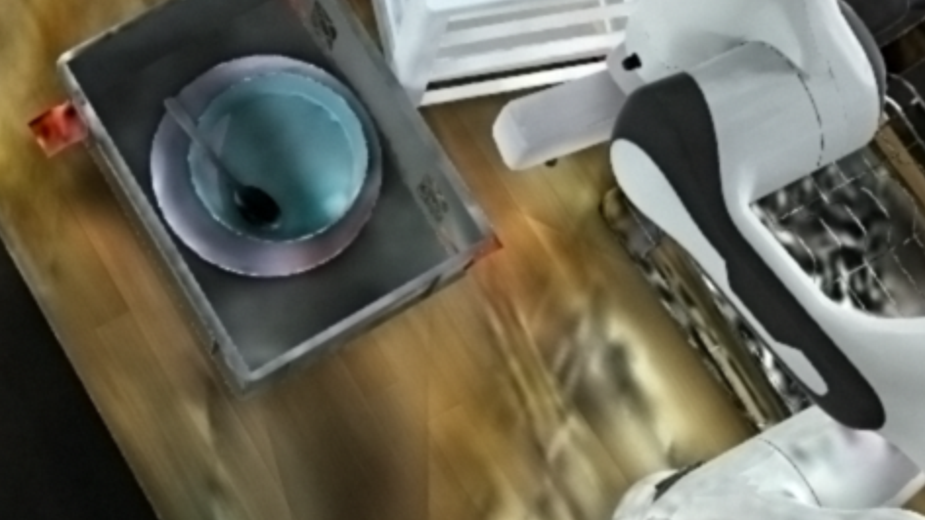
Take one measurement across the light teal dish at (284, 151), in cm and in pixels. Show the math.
Physical span ≈ 18.7 cm
Opposite edges: (217, 218), (340, 95)
Apparent span = √((340 - 217)² + (218 - 95)²) = 174 px
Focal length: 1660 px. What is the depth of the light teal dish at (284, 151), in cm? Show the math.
Depth = focal length · physical span / apparent span = 1660 · 18.7 / 174 = 178.4 cm
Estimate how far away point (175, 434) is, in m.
1.726
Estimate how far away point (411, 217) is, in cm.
178.9
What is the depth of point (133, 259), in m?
1.770
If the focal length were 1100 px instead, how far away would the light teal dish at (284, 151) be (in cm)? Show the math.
Depth = focal length · physical span / apparent span = 1100 · 18.7 / 174 = 118.2 cm
